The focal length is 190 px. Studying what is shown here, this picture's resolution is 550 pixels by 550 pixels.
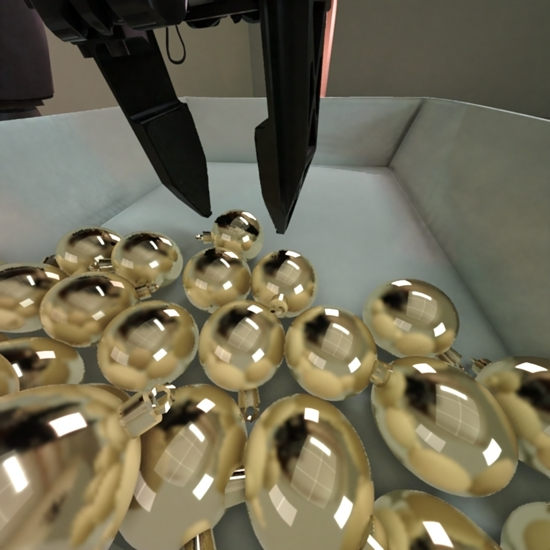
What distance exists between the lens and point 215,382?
0.061 m

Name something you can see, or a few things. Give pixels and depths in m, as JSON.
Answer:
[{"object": "gold ornament ball", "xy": [234, 222], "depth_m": 0.101}]

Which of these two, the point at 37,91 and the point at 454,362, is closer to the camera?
the point at 454,362

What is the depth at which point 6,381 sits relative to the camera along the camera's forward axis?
42 mm

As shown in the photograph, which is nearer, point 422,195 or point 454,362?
point 454,362

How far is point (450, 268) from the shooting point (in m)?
0.115

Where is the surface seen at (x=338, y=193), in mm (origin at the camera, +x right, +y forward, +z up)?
(60, 183, 78)

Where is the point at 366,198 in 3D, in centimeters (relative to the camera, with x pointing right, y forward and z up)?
(8.3, 17.6, 7.0)

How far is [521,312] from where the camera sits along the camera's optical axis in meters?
0.080

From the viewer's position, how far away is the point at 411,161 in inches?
7.22

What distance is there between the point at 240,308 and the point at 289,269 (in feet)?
0.080

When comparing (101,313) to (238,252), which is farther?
(238,252)

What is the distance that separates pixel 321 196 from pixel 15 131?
20.7 centimetres

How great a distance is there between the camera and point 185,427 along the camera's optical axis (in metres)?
0.043

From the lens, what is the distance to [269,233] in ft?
0.469

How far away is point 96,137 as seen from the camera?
5.86 inches

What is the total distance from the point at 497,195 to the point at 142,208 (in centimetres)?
24.5

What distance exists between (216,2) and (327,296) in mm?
118
